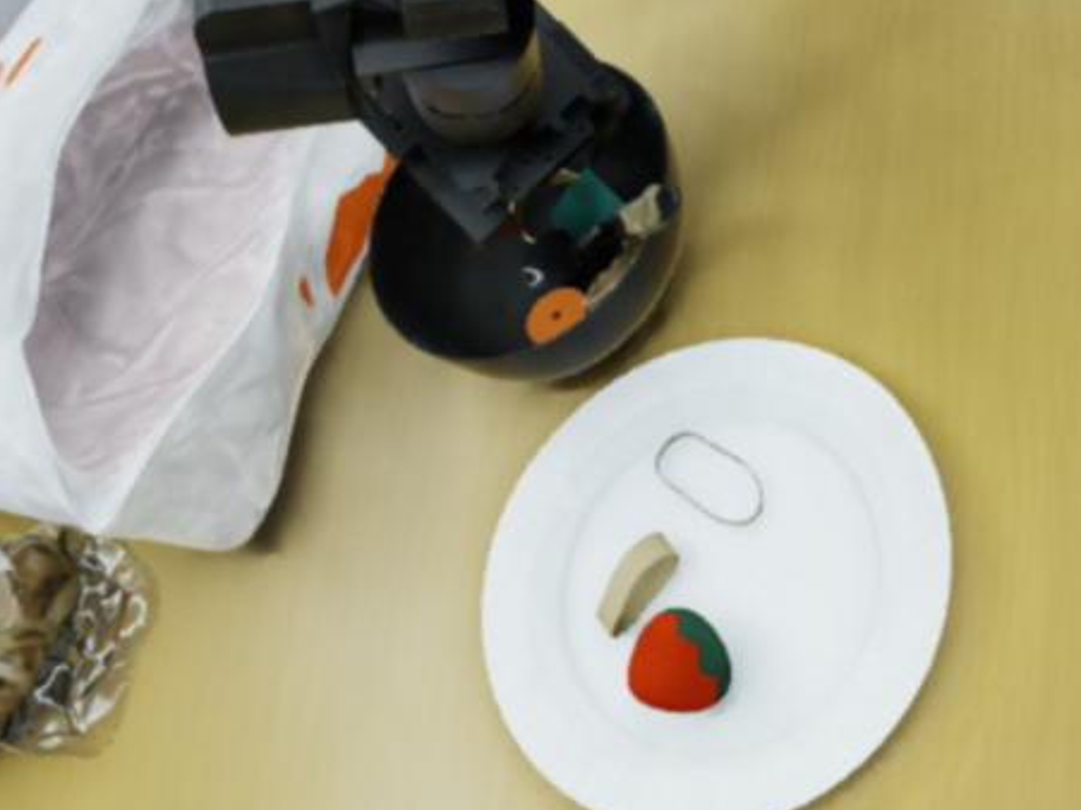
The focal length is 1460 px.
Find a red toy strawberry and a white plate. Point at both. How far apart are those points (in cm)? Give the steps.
Red toy strawberry: pixel (681, 665), depth ≈ 59.9 cm
White plate: pixel (844, 509), depth ≈ 64.3 cm
Offset in the image plane ≈ 9.4 cm
Depth offset = 64.3 - 59.9 = 4.4 cm
Total distance = √(offset in the image plane² + depth offset²) = √(9.4² + 4.4²) = 10.4 cm
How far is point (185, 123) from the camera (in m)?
0.95
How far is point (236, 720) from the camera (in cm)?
74.1
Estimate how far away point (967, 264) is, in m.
0.67
